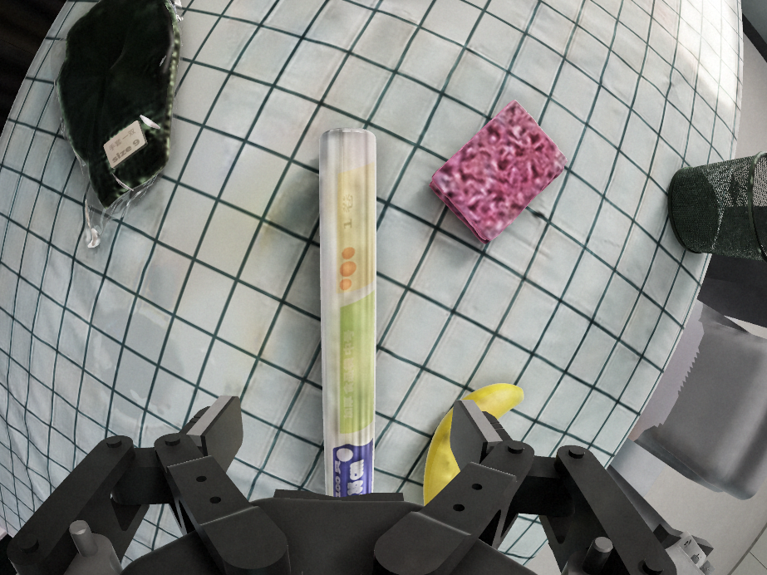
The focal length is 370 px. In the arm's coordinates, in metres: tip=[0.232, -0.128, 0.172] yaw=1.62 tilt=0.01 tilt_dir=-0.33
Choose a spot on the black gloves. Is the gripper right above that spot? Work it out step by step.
Black gloves: pixel (135, 51)
Going straight down, the gripper lands at: (351, 353)
Offset right in the picture ≈ -0.174 m
Offset up in the picture ≈ 0.236 m
Picture right, in the arm's axes = (cos(yaw), sin(yaw)) = (cos(1.62), sin(1.62)) = (-0.049, 0.999)
Picture up, in the arm's axes = (-sin(yaw), cos(yaw)) = (-0.999, -0.049)
Move = offset right × picture right + offset up × picture up = -0.174 × (-0.049, 0.999) + 0.236 × (-0.999, -0.049) = (-0.227, -0.185) m
New position = tip + move = (0.232, -0.128) + (-0.227, -0.185) = (0.005, -0.313) m
Distance to move = √((-0.227)² + (-0.185)²) = 0.293 m
Lined up (within 0.02 m)? 0.293 ≥ 0.02, so no
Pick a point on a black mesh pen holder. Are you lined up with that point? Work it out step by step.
Black mesh pen holder: pixel (694, 203)
Going straight down, the gripper lands at: (351, 353)
Offset right in the picture ≈ 0.284 m
Offset up in the picture ≈ 0.126 m
Picture right, in the arm's axes = (cos(yaw), sin(yaw)) = (cos(1.62), sin(1.62)) = (-0.049, 0.999)
Picture up, in the arm's axes = (-sin(yaw), cos(yaw)) = (-0.999, -0.049)
Move = offset right × picture right + offset up × picture up = 0.284 × (-0.049, 0.999) + 0.126 × (-0.999, -0.049) = (-0.140, 0.278) m
New position = tip + move = (0.232, -0.128) + (-0.140, 0.278) = (0.092, 0.150) m
Distance to move = √((-0.140)² + 0.278²) = 0.311 m
Lined up (within 0.02 m)? 0.311 ≥ 0.02, so no
